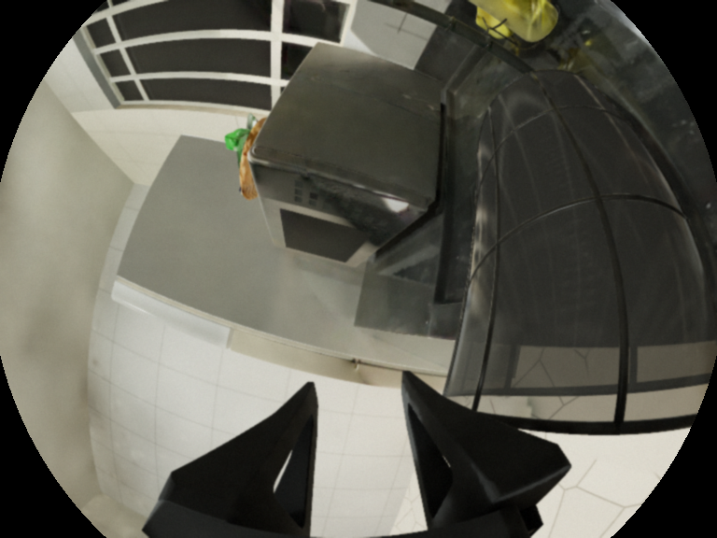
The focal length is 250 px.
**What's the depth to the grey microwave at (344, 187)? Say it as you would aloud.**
fourteen inches

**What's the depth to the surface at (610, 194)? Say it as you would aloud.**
three inches

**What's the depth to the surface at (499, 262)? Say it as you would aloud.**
five inches

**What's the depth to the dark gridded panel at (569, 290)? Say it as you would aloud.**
three inches

